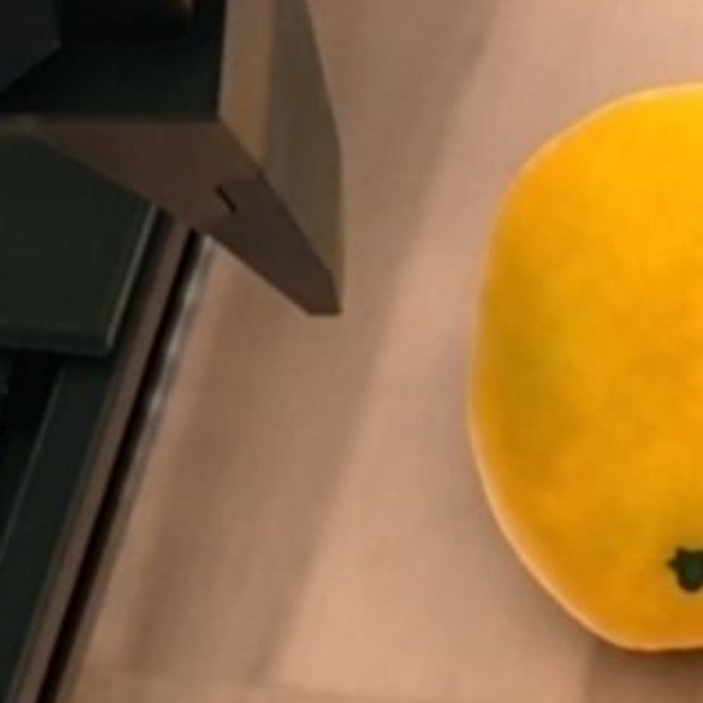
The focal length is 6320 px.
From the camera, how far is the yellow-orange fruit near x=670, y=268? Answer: ~66.5 centimeters
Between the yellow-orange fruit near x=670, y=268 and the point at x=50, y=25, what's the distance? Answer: ~9.2 centimeters
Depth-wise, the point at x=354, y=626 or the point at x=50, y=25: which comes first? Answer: The point at x=50, y=25
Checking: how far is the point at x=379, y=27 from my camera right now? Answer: ~77.0 centimeters
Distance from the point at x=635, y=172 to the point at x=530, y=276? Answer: ~1.6 centimeters
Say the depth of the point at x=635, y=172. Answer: ~67.9 centimeters
